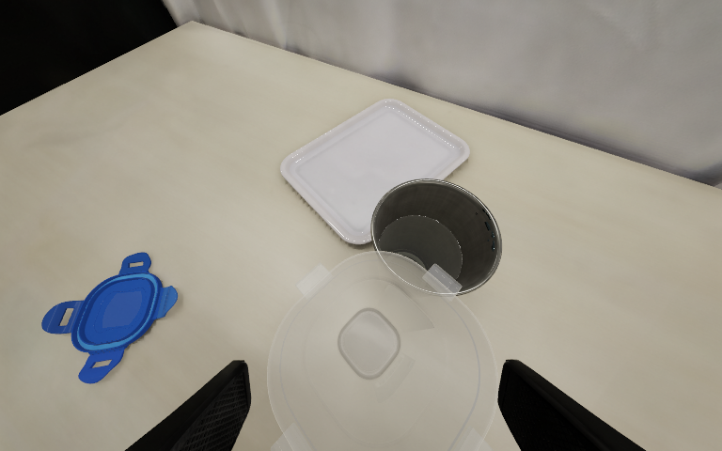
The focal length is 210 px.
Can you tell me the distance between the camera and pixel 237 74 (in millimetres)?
454

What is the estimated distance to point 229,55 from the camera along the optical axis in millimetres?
489

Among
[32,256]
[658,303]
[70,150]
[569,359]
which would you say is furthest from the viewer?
[70,150]

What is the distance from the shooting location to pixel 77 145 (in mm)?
361

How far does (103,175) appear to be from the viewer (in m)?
0.331

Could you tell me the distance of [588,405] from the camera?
200 millimetres

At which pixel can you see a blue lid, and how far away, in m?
(107, 315), 0.235 m

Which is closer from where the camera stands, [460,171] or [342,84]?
[460,171]

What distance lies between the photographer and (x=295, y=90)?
16.80 inches

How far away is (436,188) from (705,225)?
16.48 inches

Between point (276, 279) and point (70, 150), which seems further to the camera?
point (70, 150)

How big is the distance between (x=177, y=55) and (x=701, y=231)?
987 mm

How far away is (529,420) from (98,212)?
19.40 inches

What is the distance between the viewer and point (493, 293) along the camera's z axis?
0.808 feet

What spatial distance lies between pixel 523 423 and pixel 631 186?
0.439 meters

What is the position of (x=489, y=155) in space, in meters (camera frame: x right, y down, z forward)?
(0.208, -0.114, 0.344)

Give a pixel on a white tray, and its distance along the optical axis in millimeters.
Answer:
(347,160), 338 millimeters

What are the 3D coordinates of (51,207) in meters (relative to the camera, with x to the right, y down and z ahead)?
(-0.446, -0.026, 0.305)

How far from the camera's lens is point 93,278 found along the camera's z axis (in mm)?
258
